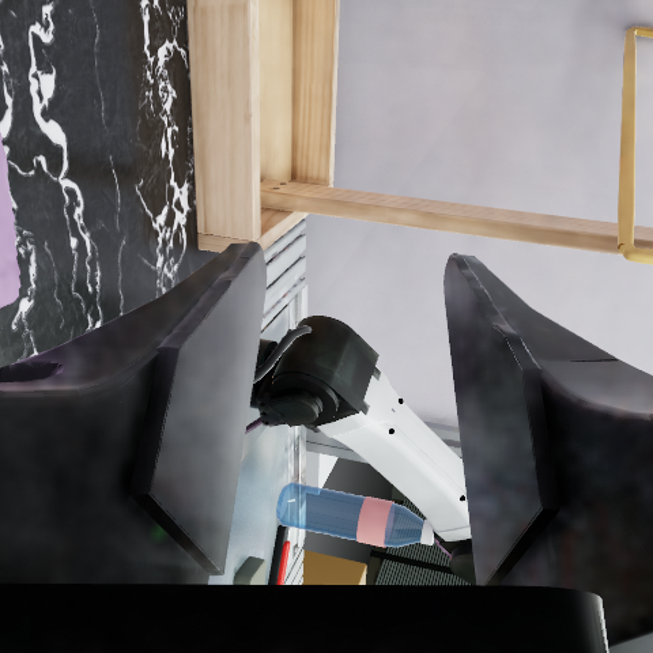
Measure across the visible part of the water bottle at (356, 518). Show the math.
Real size ≈ 5.8 cm
Edges: (352, 539), (361, 495)
Size in pixels = √((361 - 352)² + (539 - 495)²) = 45 px
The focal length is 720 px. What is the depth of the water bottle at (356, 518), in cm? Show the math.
Depth = focal length × real size / size in pixels = 720 × 5.8 / 45 = 92.8 cm
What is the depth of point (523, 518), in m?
0.089
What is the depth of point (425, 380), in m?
1.004
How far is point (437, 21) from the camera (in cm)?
81.2
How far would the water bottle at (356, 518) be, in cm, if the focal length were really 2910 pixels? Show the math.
Depth = focal length × real size / size in pixels = 2910 × 5.8 / 45 = 375.1 cm
